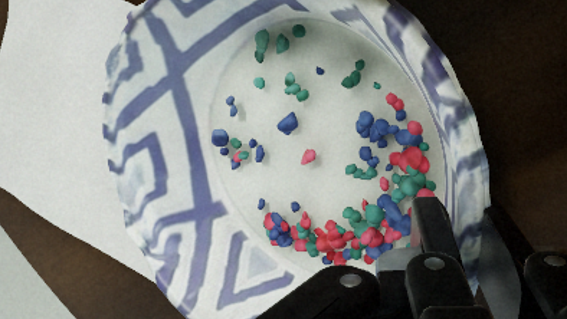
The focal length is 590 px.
Prompt: Let me know whether the spot at (180, 22) is farther from the camera than 500 millimeters. Format: JSON
Response: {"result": false}

Prompt: How far does the spot at (105, 125) lie from the point of view of this shot, in millimetres? Format: JSON
Response: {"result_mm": 231}

Prompt: how much behind the spot at (363, 102) is the spot at (291, 219)
In millimetres, please. Format: JSON
Response: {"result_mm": 35}

Prompt: Does the spot at (114, 134) lie beyond 500 millimeters of the camera? Format: JSON
Response: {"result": false}

Prompt: Measured from the camera, is the spot at (419, 308) farther than the spot at (287, 88)? Format: JSON
Response: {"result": false}

Prompt: How much distance lies between the spot at (291, 219) and the gravel near (277, 222), point to point, in millimetres? Format: JSON
Response: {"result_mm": 6}

